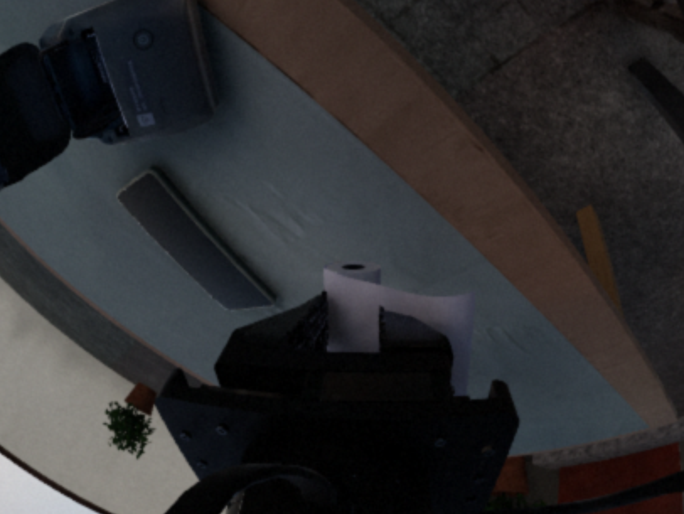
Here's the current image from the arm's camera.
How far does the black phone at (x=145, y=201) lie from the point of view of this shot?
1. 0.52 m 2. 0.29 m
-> 2
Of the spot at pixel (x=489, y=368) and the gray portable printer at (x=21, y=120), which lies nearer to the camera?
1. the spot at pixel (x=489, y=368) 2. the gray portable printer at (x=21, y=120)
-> 2
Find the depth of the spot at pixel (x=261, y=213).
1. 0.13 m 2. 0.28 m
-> 2
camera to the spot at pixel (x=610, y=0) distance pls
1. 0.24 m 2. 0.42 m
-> 2
